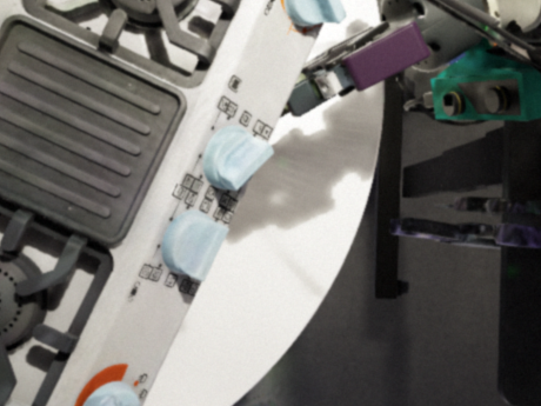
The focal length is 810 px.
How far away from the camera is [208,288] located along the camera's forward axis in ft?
2.826

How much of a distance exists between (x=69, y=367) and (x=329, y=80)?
0.881 ft

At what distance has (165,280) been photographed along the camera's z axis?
1.680 ft

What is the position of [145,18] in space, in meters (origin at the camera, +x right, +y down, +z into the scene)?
(-0.080, -0.117, 0.516)

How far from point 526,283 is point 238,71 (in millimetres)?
484

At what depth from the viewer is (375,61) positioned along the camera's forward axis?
0.577m

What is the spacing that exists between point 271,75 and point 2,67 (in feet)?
0.544

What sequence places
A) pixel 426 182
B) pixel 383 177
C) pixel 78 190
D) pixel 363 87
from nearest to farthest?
1. pixel 78 190
2. pixel 363 87
3. pixel 426 182
4. pixel 383 177

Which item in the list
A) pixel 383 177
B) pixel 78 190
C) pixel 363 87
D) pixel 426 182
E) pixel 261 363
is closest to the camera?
pixel 78 190

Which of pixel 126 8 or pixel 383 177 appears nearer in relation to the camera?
pixel 126 8

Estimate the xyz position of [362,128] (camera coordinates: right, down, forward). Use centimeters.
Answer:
(10.1, -8.1, 88.1)

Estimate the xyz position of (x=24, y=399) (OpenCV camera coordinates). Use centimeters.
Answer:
(-15.6, 12.5, 51.5)

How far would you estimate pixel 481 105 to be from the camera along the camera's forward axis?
0.673 metres

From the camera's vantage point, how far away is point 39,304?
0.505 m

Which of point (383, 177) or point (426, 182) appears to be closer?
point (426, 182)

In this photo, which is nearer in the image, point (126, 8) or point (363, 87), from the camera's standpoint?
point (126, 8)

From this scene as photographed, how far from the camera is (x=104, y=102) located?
0.493 m

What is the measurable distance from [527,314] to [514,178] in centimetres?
14.5

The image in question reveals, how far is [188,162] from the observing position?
0.499 metres

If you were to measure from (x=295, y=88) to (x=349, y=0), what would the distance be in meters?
0.332

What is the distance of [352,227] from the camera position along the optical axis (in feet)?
2.875

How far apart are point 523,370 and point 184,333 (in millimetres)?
362

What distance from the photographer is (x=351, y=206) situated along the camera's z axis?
0.877m
